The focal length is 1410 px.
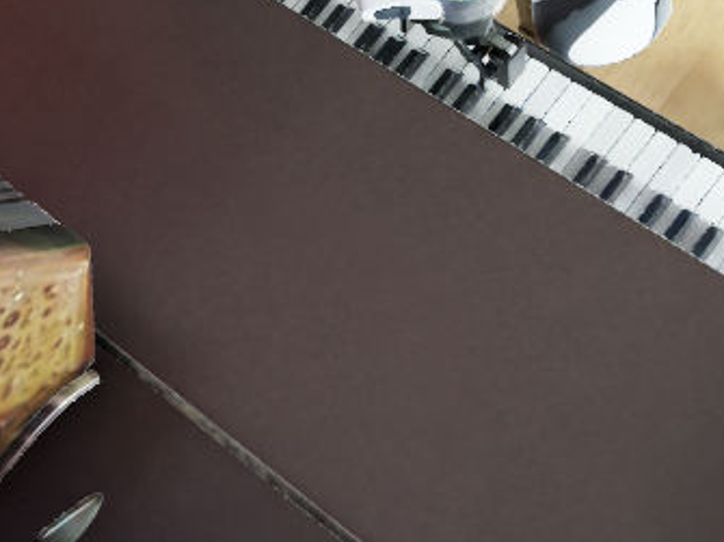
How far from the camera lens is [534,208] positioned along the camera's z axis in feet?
2.32

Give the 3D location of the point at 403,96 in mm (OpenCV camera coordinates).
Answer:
(21, -92, 743)

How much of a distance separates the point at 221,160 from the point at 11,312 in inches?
6.66

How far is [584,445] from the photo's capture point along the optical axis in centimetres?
66.3

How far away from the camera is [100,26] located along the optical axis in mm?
795

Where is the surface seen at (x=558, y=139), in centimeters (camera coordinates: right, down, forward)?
(18.0, -12.2, 131.6)

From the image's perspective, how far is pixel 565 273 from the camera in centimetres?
69.4

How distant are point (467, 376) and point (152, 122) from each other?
22.8cm

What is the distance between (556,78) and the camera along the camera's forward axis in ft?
4.42

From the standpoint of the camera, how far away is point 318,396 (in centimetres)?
69.5

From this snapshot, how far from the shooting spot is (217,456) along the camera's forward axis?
694 mm

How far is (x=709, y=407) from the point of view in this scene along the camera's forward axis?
2.162 ft

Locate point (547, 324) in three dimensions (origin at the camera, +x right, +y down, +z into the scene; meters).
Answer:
(0.089, 0.026, 0.686)

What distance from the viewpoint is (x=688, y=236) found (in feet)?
4.17
